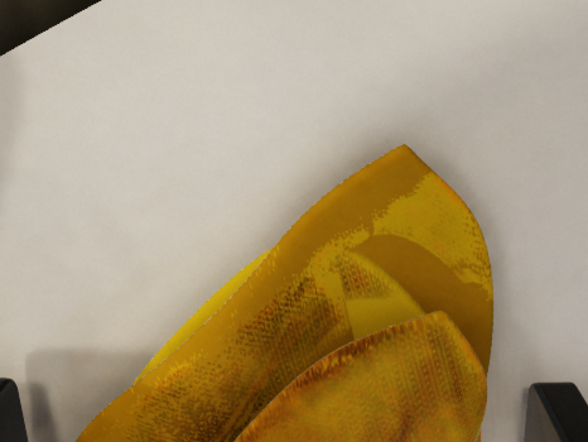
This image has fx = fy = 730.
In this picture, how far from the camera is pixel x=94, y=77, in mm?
Depth: 113 millimeters.
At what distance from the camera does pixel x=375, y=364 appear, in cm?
Roughly 11.4 centimeters.
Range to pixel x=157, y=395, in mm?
It's roughly 119 millimeters from the lens.
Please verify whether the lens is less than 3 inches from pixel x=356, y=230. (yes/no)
No.
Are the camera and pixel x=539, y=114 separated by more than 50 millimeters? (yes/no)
Yes.
